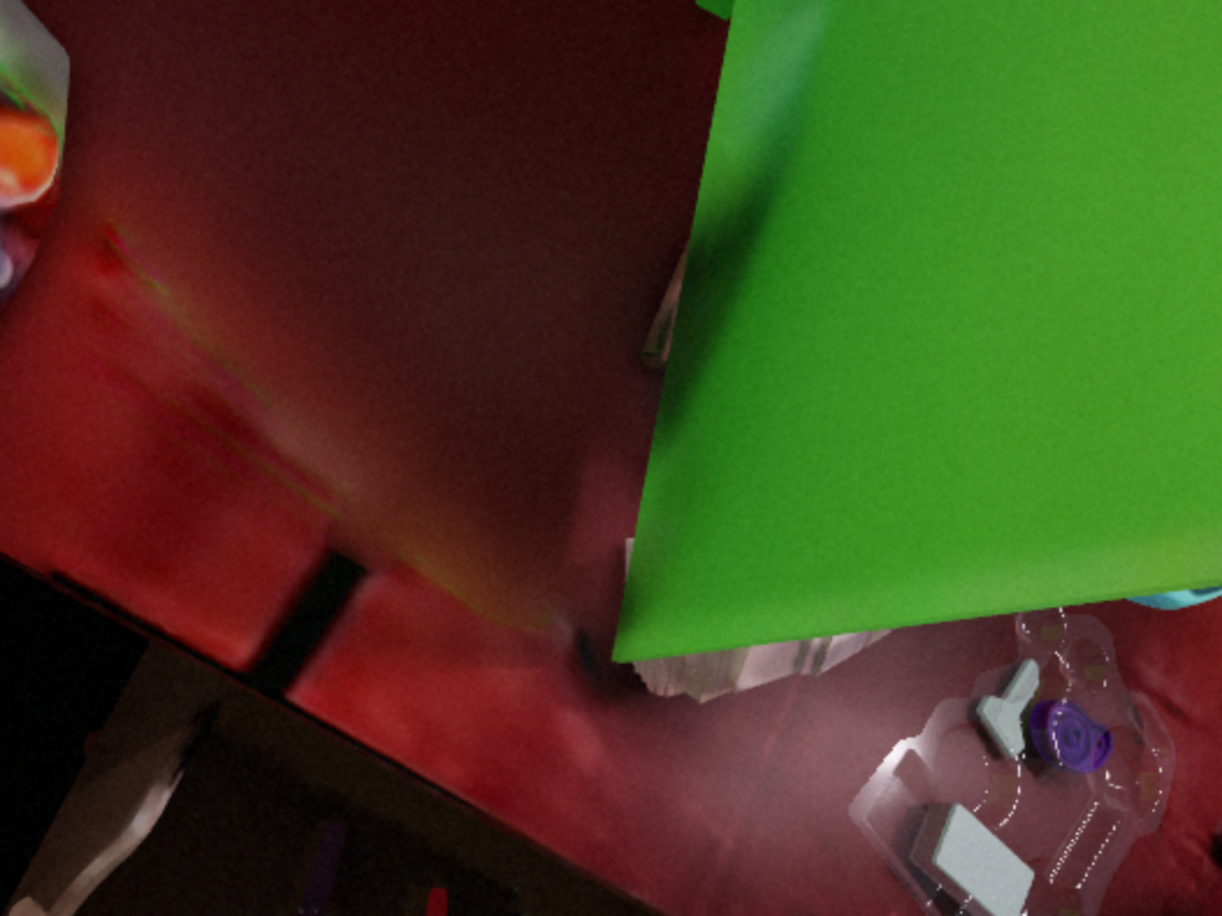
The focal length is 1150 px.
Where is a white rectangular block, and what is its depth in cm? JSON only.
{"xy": [944, 838], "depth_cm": 51.1}
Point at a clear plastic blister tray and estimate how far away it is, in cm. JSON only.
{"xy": [1044, 784], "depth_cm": 54.5}
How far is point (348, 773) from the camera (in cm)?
79.6
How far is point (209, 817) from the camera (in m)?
0.751
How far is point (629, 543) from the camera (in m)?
0.489
